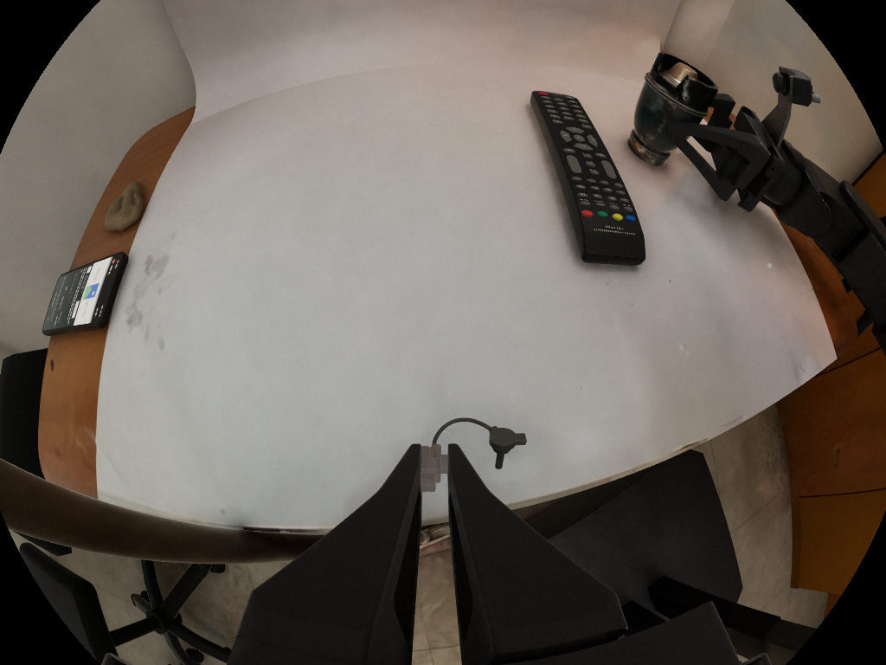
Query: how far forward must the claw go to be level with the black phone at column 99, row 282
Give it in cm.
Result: 10.6 centimeters
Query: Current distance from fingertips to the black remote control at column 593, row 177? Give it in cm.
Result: 20.8 centimeters
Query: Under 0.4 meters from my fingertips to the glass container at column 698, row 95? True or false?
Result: True
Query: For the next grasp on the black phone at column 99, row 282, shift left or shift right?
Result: Left
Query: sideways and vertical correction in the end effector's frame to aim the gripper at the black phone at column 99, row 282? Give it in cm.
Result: 30.7 centimeters left / 5.2 centimeters up
